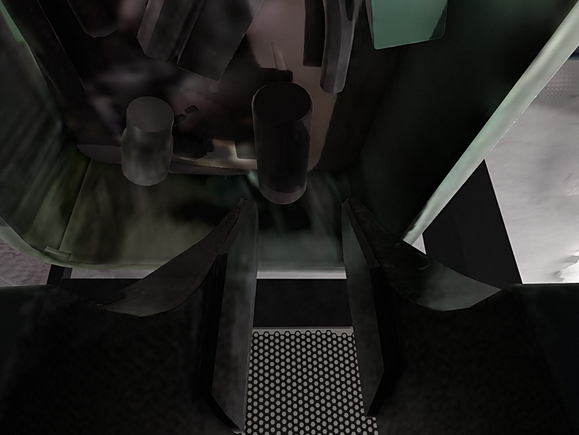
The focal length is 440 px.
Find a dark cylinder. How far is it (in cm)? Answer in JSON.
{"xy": [293, 126], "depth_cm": 12.4}
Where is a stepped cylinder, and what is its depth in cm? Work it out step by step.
Location: (146, 135)
Endpoints: (121, 140), (173, 141)
Span in the image = sqrt((173 - 121)^2 + (141 - 140)^2) = 52 px
Real span: about 1.6 cm
Depth = focal length * real span / span in the image = 440 * 1.6 / 52 = 13.5 cm
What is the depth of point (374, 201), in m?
0.162
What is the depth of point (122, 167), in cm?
14.9
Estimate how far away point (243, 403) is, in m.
0.115
